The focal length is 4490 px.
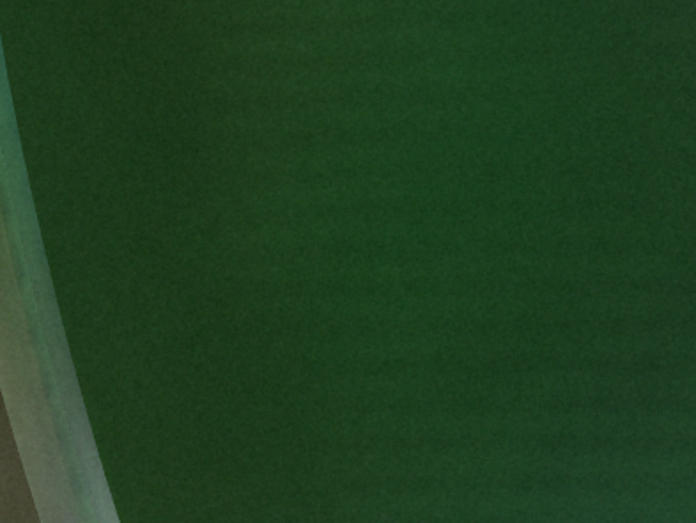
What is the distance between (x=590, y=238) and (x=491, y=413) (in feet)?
0.055

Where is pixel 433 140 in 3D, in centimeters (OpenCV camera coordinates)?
(0.7, -1.0, 37.6)

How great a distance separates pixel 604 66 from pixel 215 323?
0.132 ft

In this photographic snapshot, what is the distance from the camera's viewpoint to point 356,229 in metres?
0.378

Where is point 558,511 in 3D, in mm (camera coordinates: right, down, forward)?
(17, 21, 371)

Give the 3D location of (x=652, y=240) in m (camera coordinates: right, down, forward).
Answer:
(0.025, -0.002, 0.370)

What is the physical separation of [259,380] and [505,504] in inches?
0.95

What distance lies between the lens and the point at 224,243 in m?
0.382

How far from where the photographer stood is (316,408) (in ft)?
1.240

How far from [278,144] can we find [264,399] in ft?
0.071

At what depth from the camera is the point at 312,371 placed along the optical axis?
37.8 cm

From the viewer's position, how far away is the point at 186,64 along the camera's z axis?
0.385 metres

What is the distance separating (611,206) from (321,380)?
29mm

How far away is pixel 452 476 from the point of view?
1.226 ft

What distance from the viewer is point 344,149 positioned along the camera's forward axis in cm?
37.9

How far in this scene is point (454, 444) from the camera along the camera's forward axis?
374mm

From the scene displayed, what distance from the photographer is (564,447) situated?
37.1 centimetres
